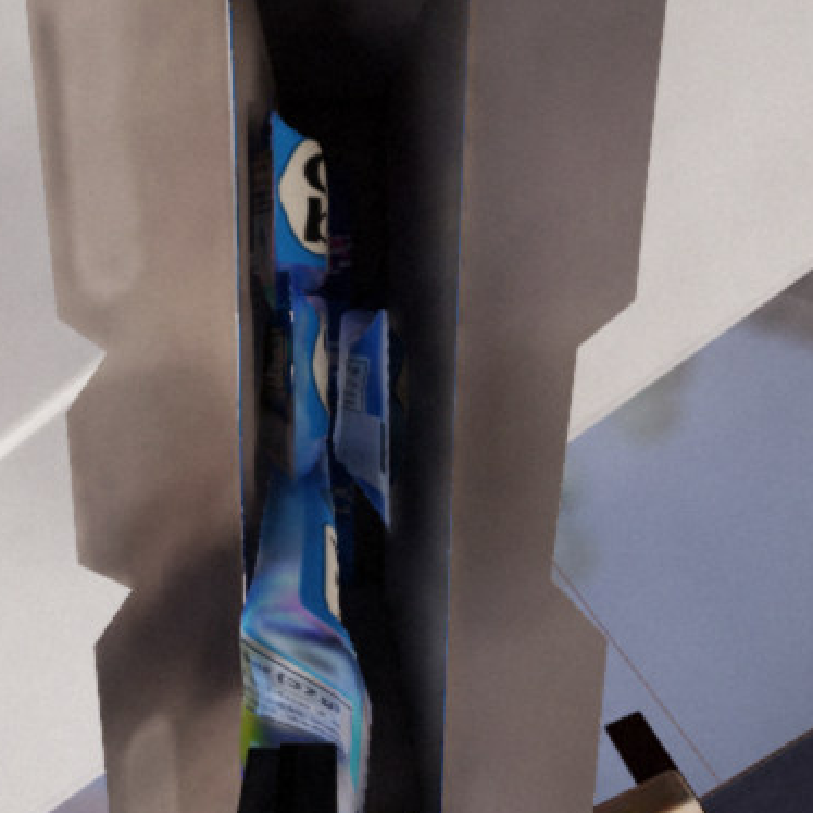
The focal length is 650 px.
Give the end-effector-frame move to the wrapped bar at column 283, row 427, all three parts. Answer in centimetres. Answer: Left: 0.6cm, up: 3.5cm and forward: 7.2cm.
